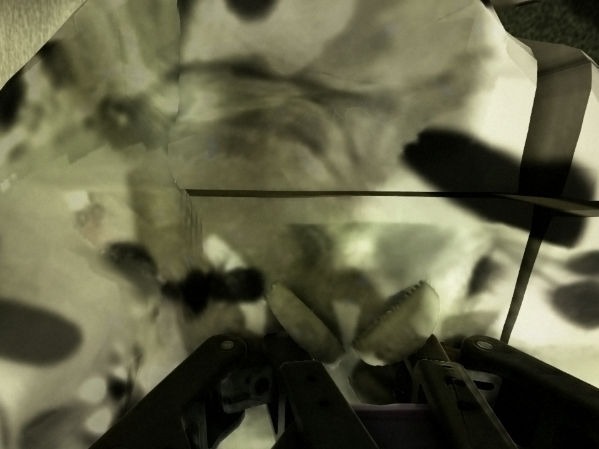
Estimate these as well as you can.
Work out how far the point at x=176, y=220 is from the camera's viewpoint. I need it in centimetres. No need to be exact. It's about 12 centimetres away.
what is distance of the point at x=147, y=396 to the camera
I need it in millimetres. Looks like 84 millimetres.
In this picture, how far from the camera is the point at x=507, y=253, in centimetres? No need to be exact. It's 13 centimetres away.
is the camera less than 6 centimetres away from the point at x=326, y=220 no
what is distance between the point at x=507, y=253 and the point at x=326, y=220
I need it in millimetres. roughly 65 millimetres
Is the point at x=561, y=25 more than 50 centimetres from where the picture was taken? no
